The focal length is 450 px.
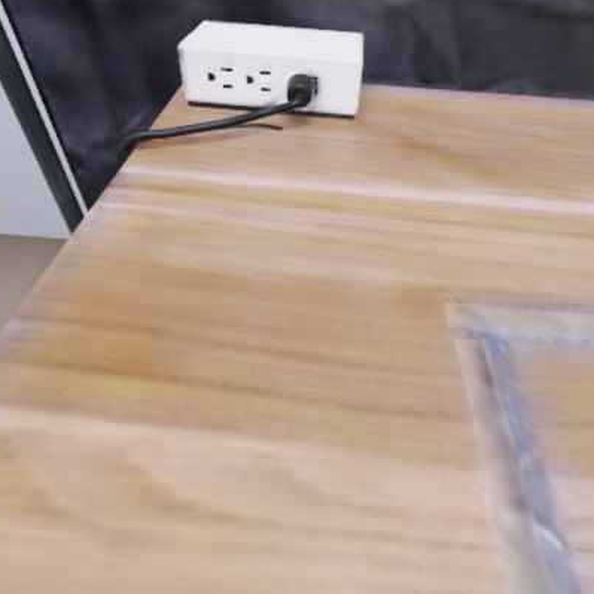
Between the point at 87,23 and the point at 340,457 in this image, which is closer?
the point at 340,457

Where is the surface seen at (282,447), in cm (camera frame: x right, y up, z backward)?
(-0.5, -5.4, -17.6)

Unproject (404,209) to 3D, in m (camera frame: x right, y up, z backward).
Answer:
(0.067, 0.055, -0.271)

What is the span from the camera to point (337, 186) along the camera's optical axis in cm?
28.6

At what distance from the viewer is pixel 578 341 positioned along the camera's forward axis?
208 mm

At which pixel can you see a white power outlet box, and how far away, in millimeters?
(274, 85), 332 millimeters

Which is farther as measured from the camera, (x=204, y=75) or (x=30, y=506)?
(x=204, y=75)

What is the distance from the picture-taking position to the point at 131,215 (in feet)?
0.863

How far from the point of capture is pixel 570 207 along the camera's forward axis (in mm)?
276

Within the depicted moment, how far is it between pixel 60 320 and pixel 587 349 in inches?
9.48

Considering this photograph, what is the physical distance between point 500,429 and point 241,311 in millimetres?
121

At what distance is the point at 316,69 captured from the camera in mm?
319

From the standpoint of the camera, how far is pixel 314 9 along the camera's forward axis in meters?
0.361

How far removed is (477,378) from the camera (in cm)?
19.5

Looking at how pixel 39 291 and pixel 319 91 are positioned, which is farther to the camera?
pixel 319 91

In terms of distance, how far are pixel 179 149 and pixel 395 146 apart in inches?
6.15

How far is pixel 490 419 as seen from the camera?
18.3 centimetres

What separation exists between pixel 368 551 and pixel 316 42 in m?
0.335
